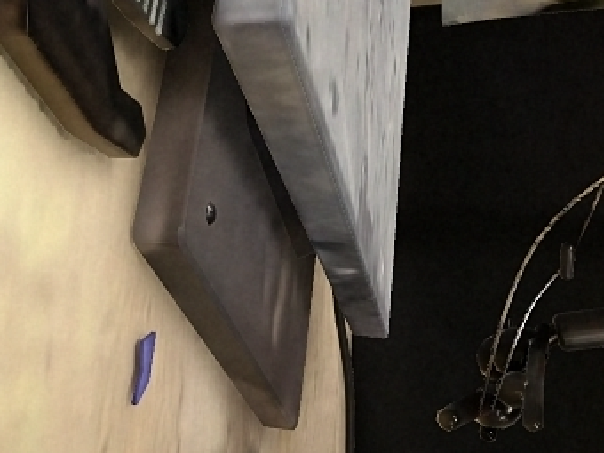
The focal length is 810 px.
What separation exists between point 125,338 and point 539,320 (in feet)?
0.817

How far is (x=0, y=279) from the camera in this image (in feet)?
0.299

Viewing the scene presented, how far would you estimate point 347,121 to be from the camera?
15.6 centimetres

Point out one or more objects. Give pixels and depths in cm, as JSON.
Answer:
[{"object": "mottled grey slab", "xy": [309, 68], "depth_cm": 12.1}]

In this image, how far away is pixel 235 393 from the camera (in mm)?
190

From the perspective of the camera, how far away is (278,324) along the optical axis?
19.0cm

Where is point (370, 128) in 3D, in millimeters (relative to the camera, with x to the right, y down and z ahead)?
(15, -22, 188)

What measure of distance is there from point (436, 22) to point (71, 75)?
0.289m

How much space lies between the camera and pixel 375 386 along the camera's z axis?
358 mm

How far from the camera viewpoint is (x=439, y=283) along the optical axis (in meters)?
0.354

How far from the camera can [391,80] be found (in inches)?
9.01

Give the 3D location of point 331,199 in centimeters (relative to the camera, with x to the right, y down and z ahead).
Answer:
(0.5, -0.5, 15.3)

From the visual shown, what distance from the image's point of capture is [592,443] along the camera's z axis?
1.108 feet
